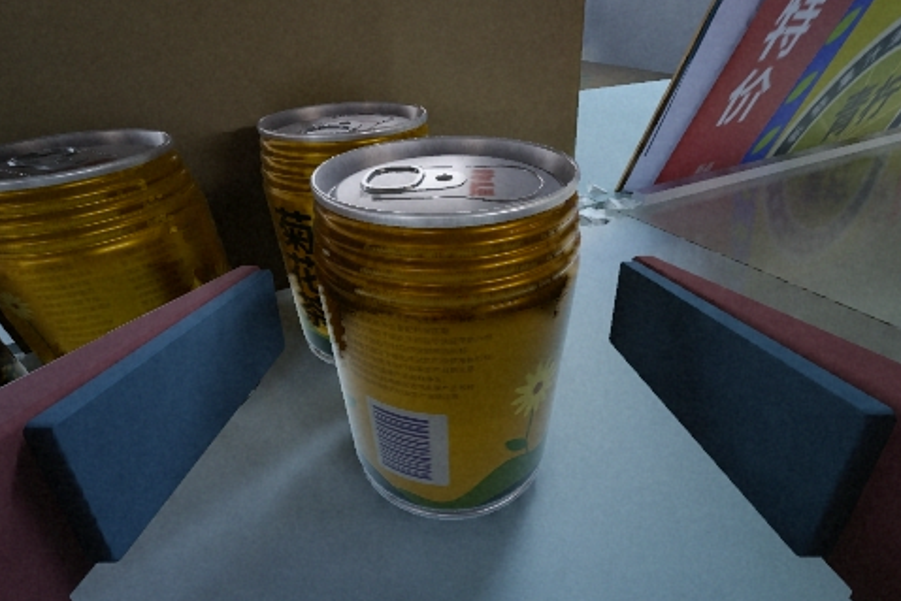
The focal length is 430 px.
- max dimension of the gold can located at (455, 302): 0.11 metres
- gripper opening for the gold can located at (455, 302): 0.05 metres
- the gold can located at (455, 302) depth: 0.08 metres
